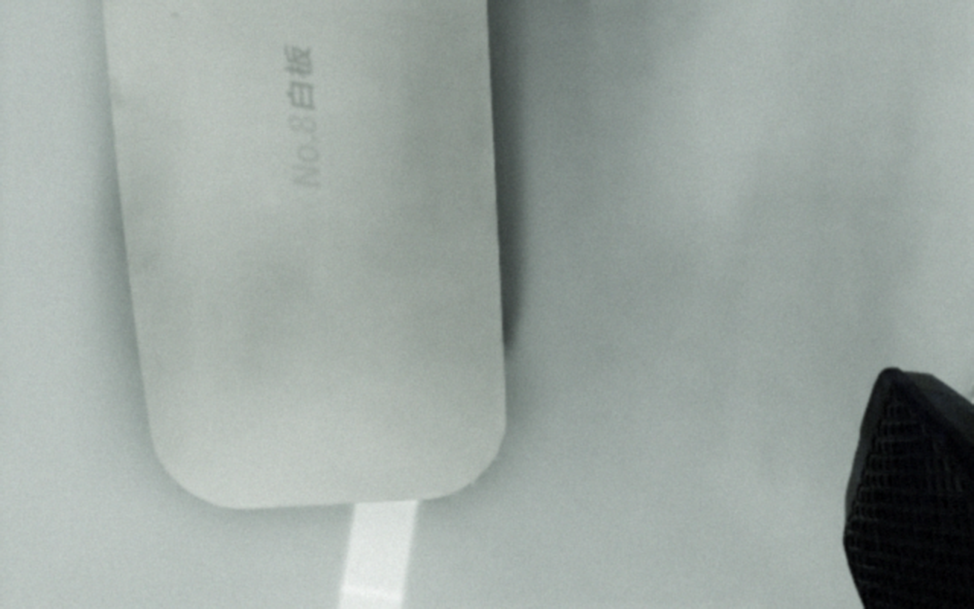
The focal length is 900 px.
the spot at (519, 17) horizontal offset from tool tip ... Right 16 millimeters.
the white eraser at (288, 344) left or right of hand ... Left.
the spot at (166, 286) left/right of gripper ... Left.
the spot at (880, 251) lateral displacement from the jaws ... Right 86 millimeters.
TCP approach offset of the white eraser ... 41 millimeters.
fingers to the spot at (166, 286) forward along the gripper's axis ... 45 millimeters.
